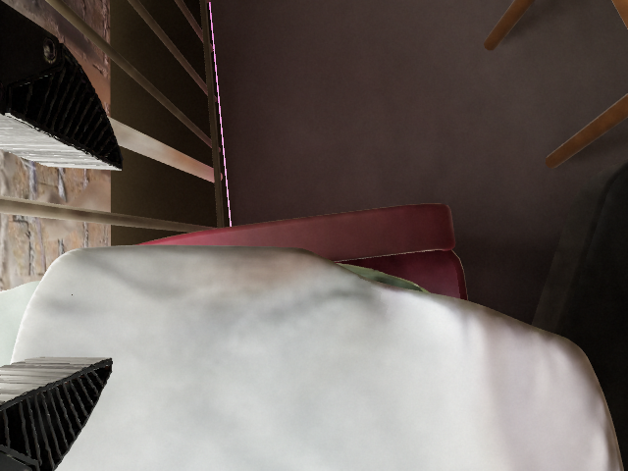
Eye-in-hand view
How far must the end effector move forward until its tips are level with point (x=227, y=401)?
30 millimetres
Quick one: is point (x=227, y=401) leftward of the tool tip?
no
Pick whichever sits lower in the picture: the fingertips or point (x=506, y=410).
point (x=506, y=410)
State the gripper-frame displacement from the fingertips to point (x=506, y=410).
right by 145 millimetres, then down by 54 millimetres, then forward by 30 millimetres
